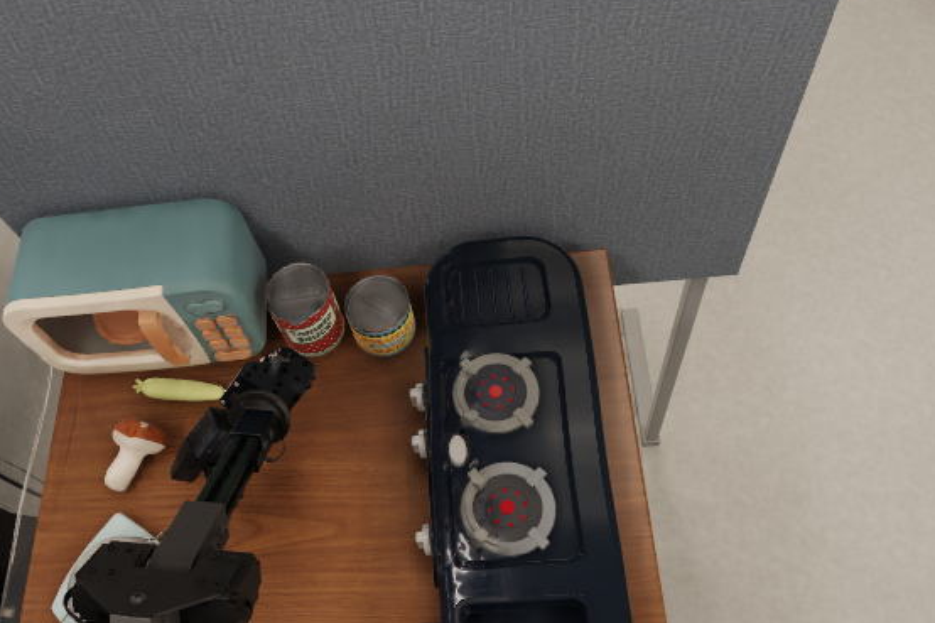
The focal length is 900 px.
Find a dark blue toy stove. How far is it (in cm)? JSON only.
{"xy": [508, 608], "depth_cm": 77.6}
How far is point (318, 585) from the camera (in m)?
0.83
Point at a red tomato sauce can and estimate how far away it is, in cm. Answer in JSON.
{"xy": [301, 326], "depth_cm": 88.3}
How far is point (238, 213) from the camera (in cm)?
88.8
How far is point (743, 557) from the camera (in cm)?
143.4
